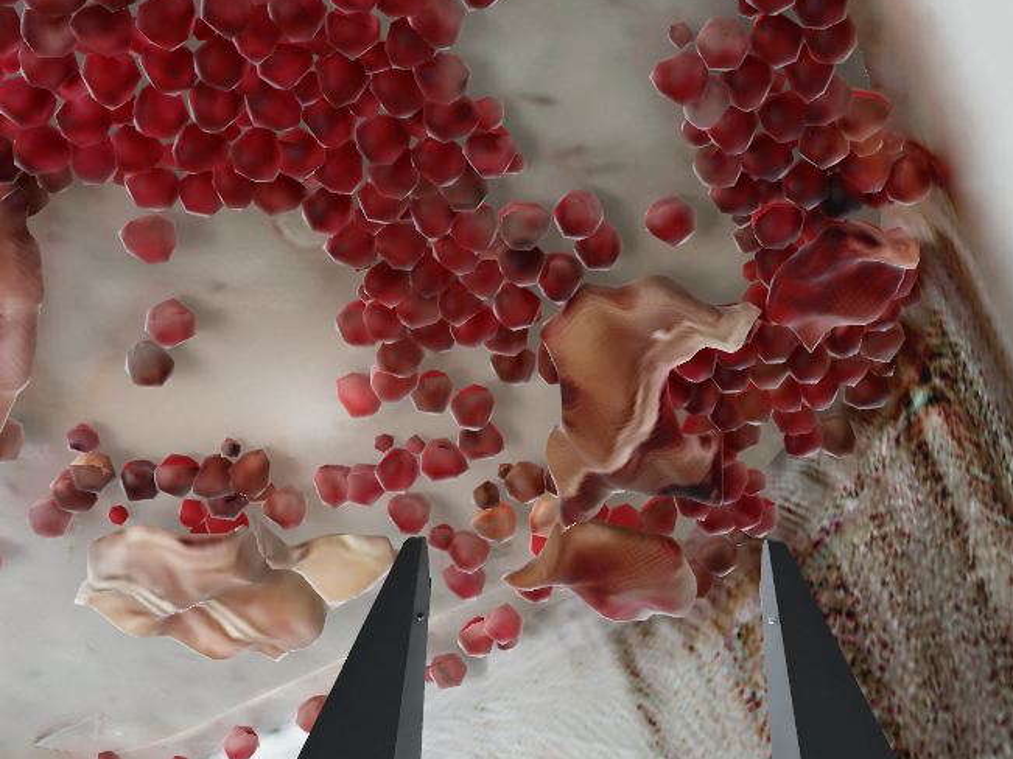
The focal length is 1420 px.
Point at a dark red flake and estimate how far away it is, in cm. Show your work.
Position in the image: (841, 274)
Edges: (800, 245), (883, 312)
Size in the image = sqrt((883 - 800)^2 + (312 - 245)^2) = 107 px
Physical size ≈ 1.1 cm
Distance from the camera = focal length * physical size / size in the image = 1420 * 1.1 / 107 = 14.6 cm
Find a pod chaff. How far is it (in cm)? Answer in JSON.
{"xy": [629, 397], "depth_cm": 14.3}
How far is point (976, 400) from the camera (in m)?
0.14
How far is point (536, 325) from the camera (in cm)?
14.6
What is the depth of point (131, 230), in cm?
13.1
